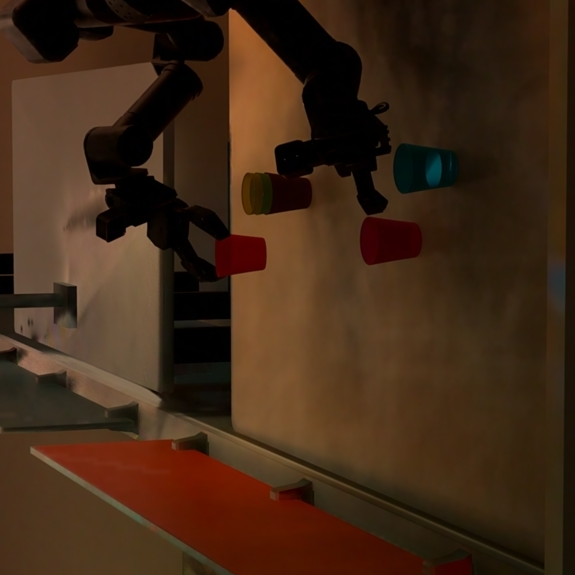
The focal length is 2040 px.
Q1. Which is at less depth: the teal plastic cup at (438,171) or the point at (135,106)?
A1. The teal plastic cup at (438,171).

Q2. Give the 3D distance separating the point at (80,8) and the teal plastic cup at (438,171). I need it in centimeters.
A2. 65 centimeters.

Q3. Give me the direct distance from the point at (276,49) to the point at (168,63). I need it in centimeters.
A3. 95 centimeters.

Q4. How much farther off is the point at (168,63) than the point at (276,49)? I need it in centimeters.
A4. 92 centimeters.

Q5. please estimate depth for the point at (107,17)
I need it in centimeters.
A5. 327 centimeters.

Q6. Distance from camera to the point at (137,143): does it exceed 200 centimeters? Yes or no?
A6. Yes.

Q7. How far does the camera sit from the point at (302,78)? I need it in centimeters.
A7. 289 centimeters.

